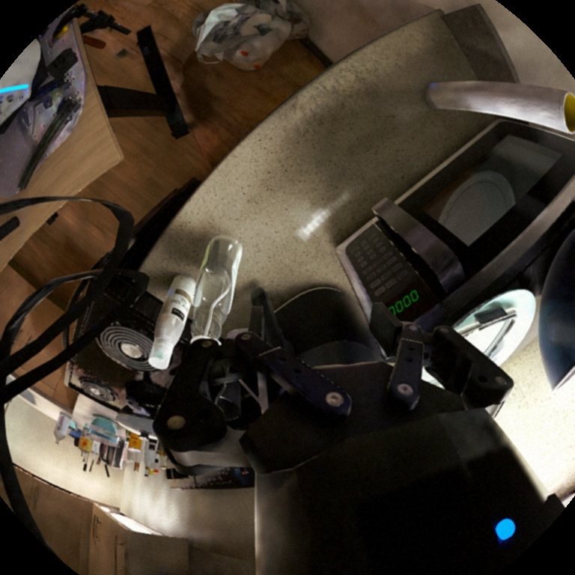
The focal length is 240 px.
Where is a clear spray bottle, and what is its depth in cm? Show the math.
Location: (217, 255)
Edge pixels: (196, 282), (233, 290)
Apparent size = sqrt((233 - 196)**2 + (290 - 282)**2) = 38 px
Actual size ~ 5.8 cm
Distance = focal length * actual size / apparent size = 240 * 5.8 / 38 = 36.6 cm
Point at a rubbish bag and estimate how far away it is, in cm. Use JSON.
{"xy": [239, 34], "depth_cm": 49.2}
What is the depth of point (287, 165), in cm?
37.5
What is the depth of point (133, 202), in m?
1.16
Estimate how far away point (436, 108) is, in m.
0.31
